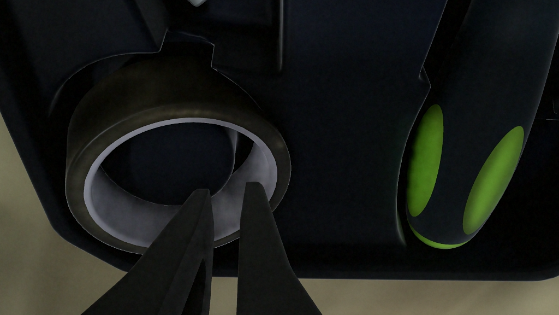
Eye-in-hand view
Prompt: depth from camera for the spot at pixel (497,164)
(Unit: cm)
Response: 11.0 cm

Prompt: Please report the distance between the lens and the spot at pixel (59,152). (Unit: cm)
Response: 11.7 cm

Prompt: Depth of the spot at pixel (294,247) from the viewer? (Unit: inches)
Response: 5.4 in

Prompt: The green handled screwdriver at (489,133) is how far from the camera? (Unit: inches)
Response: 4.1 in

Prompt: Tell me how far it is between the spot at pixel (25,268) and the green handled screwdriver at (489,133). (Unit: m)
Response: 0.178 m

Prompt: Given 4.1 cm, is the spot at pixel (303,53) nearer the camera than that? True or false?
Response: False

